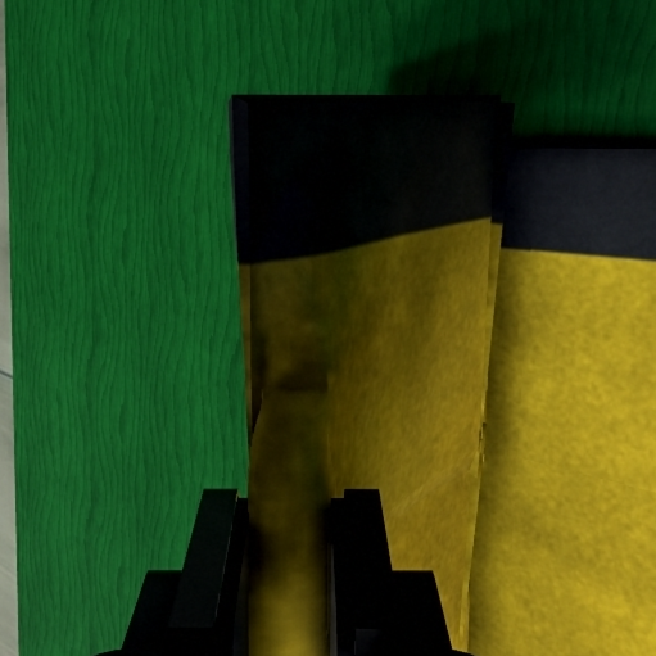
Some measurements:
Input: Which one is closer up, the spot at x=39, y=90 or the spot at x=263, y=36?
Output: The closer one is the spot at x=263, y=36.
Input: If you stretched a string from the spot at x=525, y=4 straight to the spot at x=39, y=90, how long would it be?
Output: I get 0.210 m.
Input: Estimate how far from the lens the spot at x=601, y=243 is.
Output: The depth is 0.214 m.
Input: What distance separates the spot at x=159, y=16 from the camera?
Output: About 0.313 m.
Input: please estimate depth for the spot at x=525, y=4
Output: I'd say 0.225 m.
